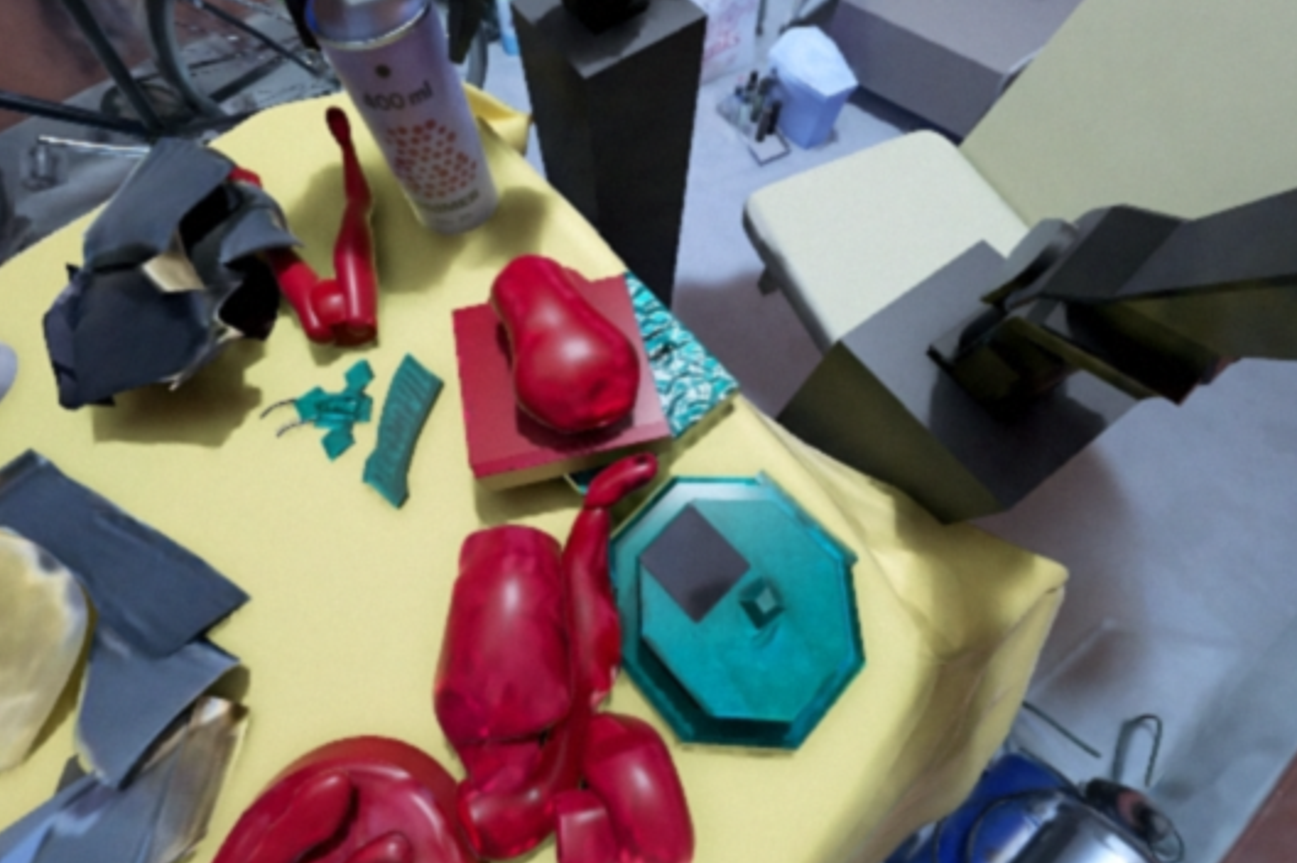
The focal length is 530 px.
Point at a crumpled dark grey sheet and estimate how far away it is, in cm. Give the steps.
Location: (143, 273)
Opposite edges: (72, 411), (256, 183)
Apparent size = √((256 - 72)² + (411 - 183)²) = 293 px
Physical size ≈ 19.7 cm
Distance = focal length · physical size / apparent size = 530 · 19.7 / 293 = 35.6 cm
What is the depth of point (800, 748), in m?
0.274
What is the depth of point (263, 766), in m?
0.285
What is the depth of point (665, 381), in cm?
33.6
